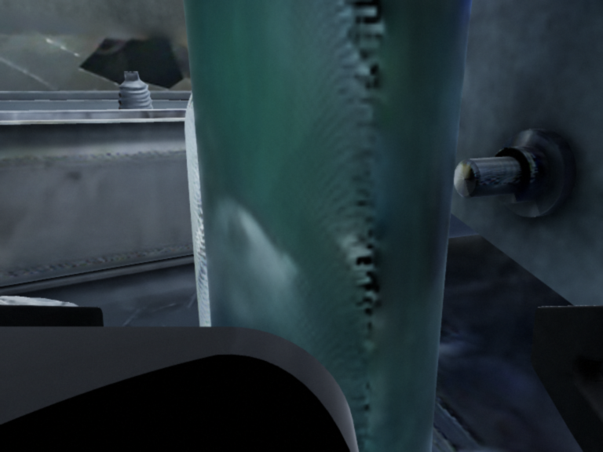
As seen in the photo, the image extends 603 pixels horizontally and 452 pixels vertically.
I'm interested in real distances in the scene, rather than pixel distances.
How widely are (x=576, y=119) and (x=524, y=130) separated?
0.021m

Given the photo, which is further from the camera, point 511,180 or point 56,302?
point 56,302

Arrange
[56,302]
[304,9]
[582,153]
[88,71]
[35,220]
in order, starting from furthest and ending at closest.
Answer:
[88,71], [35,220], [56,302], [582,153], [304,9]

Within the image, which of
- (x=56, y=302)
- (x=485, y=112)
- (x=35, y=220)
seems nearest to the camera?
(x=485, y=112)

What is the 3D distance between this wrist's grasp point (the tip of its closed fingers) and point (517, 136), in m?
0.144

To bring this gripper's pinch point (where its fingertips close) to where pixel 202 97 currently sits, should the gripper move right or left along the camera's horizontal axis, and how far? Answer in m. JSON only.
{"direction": "left", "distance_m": 0.024}

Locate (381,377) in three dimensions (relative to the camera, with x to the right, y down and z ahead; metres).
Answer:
(0.017, 0.033, 0.092)

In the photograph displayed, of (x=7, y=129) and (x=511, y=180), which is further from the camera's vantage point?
(x=7, y=129)

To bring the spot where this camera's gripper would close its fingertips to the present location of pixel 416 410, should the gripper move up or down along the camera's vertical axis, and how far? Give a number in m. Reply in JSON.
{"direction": "down", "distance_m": 0.018}

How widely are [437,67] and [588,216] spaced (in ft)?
0.414

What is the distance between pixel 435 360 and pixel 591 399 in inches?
1.31

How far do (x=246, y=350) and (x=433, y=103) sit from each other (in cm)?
7.4

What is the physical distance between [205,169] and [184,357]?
0.079m

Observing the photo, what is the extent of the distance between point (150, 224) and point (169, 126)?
0.085m

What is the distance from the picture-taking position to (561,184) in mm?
169

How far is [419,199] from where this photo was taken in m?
0.084

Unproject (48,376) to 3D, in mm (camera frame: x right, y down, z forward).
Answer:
(-10, 6, 17)

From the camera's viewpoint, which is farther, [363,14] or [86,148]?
[86,148]

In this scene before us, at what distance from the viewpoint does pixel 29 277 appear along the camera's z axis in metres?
0.344

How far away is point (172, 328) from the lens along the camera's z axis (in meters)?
0.020

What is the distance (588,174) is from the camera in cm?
16.4

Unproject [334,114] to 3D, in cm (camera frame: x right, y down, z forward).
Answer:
(0.6, -1.9, 7.4)

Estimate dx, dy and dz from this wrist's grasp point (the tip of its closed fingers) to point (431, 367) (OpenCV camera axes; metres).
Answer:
(0.028, 0.009, 0.005)

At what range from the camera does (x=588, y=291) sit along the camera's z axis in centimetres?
16.9

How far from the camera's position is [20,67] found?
0.891 meters

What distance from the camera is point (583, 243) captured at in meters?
0.169

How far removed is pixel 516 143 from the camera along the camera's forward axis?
190 millimetres
